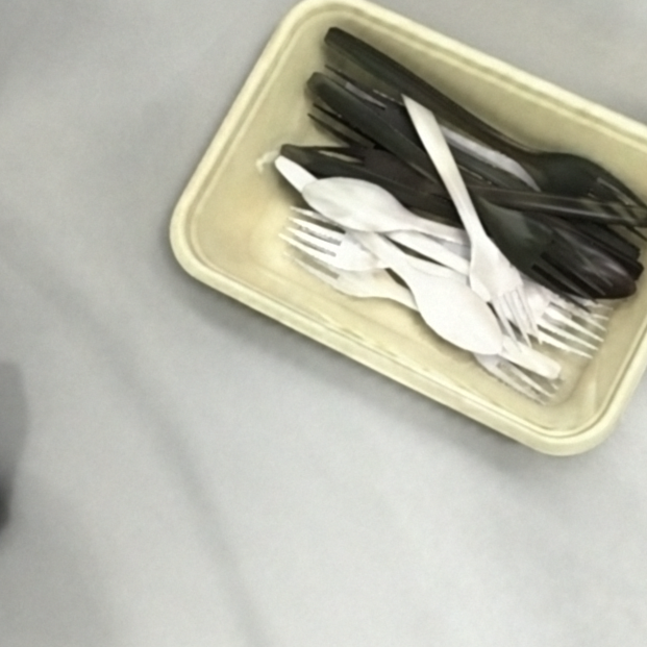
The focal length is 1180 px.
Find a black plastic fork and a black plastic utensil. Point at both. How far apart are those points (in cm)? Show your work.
Black plastic fork: pixel (509, 232), depth ≈ 54.8 cm
Black plastic utensil: pixel (444, 209), depth ≈ 56.2 cm
Offset across the image ≈ 3.3 cm
Depth offset = 56.2 - 54.8 = 1.4 cm
Straight-line distance = sqrt(offset across the image^2 + depth offset^2) = sqrt(3.3^2 + 1.4^2) = 3.6 cm
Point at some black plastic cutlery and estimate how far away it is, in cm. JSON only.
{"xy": [569, 167], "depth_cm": 55.4}
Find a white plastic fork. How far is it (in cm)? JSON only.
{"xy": [355, 257], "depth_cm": 56.5}
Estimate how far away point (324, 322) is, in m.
0.53
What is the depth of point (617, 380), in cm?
51.4
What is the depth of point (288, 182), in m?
0.59
